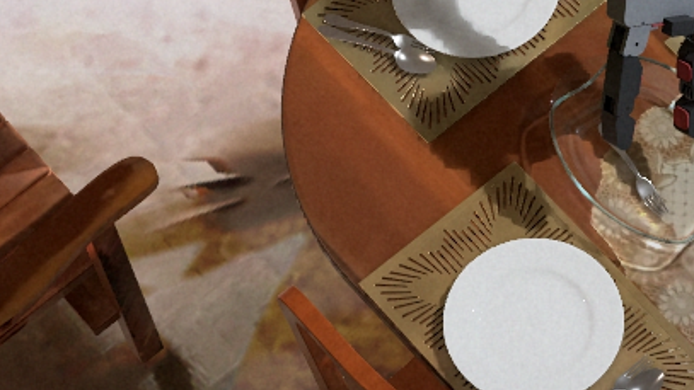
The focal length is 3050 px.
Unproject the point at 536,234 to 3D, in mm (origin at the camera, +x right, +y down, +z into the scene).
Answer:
(278, 58, 4490)

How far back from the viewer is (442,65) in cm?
462.3

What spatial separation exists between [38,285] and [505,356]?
0.793m

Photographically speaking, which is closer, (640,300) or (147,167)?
(640,300)

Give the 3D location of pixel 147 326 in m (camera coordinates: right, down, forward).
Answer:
(-0.341, 0.224, 5.216)

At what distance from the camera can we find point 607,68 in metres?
4.321

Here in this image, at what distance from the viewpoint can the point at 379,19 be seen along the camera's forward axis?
4667 millimetres

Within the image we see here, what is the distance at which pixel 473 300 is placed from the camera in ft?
14.563

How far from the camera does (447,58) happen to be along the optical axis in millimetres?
4627

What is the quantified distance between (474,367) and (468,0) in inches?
23.92

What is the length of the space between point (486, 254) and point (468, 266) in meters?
0.033

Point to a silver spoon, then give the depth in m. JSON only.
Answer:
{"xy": [416, 65], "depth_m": 4.624}

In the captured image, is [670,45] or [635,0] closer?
[635,0]

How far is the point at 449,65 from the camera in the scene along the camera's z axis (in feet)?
15.163

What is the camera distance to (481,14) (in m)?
4.649

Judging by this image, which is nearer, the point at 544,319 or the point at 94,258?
the point at 544,319

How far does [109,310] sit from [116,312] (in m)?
0.012

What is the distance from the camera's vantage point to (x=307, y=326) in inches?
162.76
